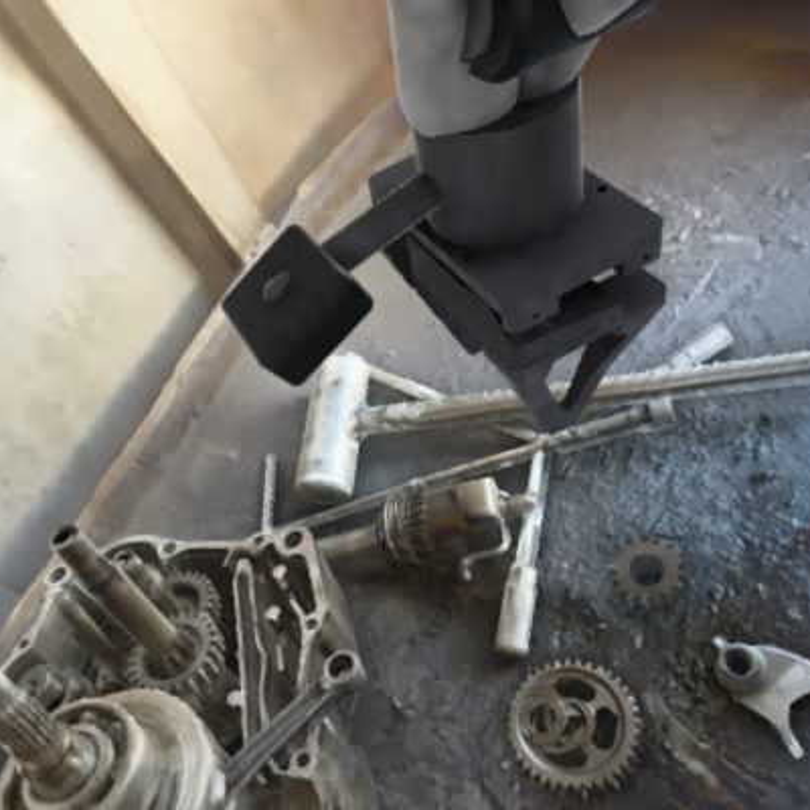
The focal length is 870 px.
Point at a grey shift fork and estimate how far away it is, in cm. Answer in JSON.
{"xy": [770, 693], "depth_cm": 41.0}
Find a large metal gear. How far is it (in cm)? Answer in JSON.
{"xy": [535, 762], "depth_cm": 43.1}
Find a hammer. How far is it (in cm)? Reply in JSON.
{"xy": [343, 422], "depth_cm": 58.4}
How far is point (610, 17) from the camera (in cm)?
21.6
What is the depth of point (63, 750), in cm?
34.3
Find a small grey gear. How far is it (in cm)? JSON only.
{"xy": [657, 598], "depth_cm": 44.4}
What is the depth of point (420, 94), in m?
0.26
